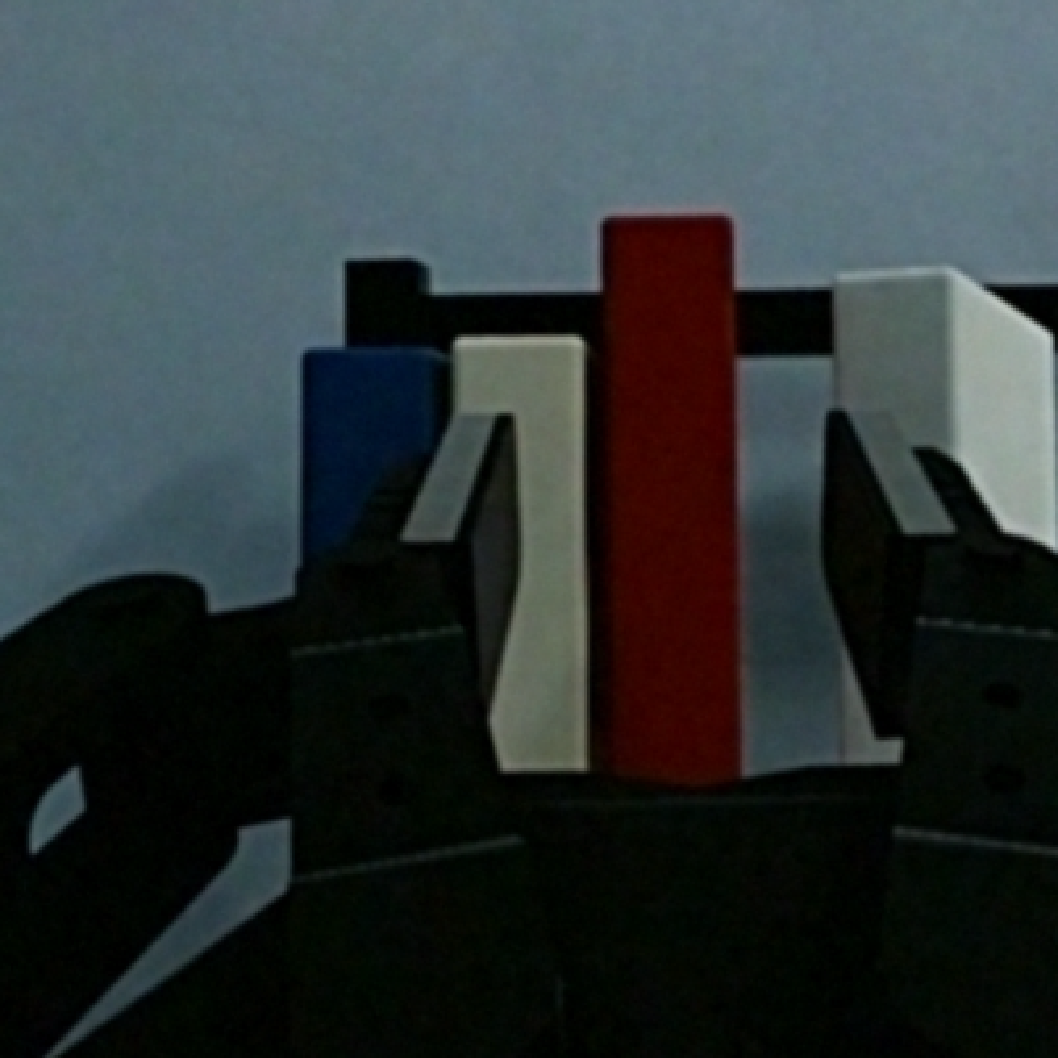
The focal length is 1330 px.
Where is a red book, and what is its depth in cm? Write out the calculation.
Position in the image: (688, 580)
Endpoints: (602, 501), (736, 499)
Apparent size = sqrt((736 - 602)**2 + (501 - 499)**2) = 134 px
Physical size ~ 2.3 cm
Distance = focal length * physical size / apparent size = 1330 * 2.3 / 134 = 22.8 cm
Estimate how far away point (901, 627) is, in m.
0.124
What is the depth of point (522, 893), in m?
0.065
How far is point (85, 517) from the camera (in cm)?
43.9
